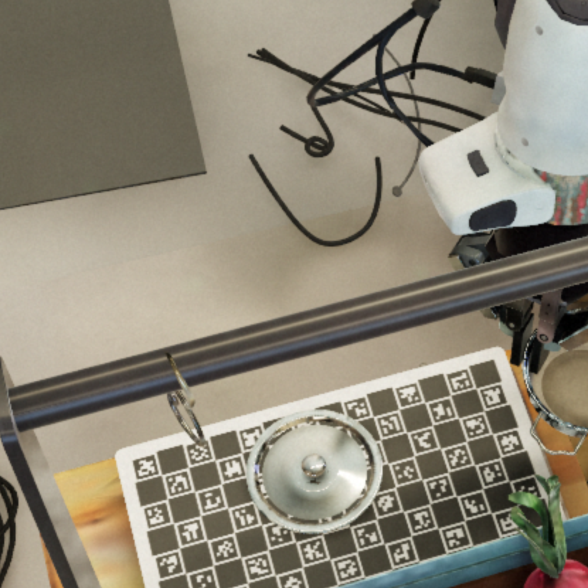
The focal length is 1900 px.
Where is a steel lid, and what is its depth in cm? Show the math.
Location: (313, 459)
Opposite edges: (262, 472), (366, 472)
Size in the image = 366 - 262 = 104 px
Actual size ≈ 7.6 cm
Depth = focal length × actual size / size in the image = 1900 × 7.6 / 104 = 138.8 cm
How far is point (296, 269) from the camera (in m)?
2.23
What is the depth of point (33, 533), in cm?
203.4
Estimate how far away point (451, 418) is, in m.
1.41
